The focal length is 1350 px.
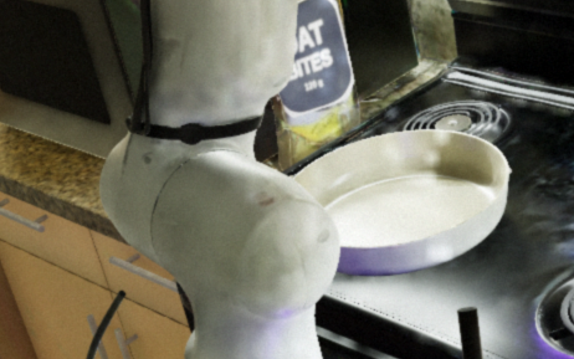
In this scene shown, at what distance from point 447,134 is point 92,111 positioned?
0.64 meters

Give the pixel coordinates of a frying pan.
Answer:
[387,216]

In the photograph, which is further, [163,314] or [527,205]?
[163,314]

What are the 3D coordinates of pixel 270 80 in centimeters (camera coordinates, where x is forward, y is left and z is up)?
(99.5, 1.2, 7.3)

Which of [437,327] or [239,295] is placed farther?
[437,327]

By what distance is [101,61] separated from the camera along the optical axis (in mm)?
2050

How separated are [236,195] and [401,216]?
74.8 cm

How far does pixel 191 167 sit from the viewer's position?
3.368ft

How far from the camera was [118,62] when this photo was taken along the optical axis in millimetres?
2014

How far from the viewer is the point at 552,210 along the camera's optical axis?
1654 mm

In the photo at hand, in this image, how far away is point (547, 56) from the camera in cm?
195.4

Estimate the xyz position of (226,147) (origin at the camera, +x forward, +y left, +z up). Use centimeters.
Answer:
(105.9, 4.7, 2.5)

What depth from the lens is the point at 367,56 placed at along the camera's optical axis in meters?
2.15

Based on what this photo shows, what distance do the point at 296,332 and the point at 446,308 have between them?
49.9cm

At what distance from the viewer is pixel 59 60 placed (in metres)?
2.15

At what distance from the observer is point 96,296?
7.531 ft

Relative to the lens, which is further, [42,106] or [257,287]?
[42,106]

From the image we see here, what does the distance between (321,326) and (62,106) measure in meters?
0.78
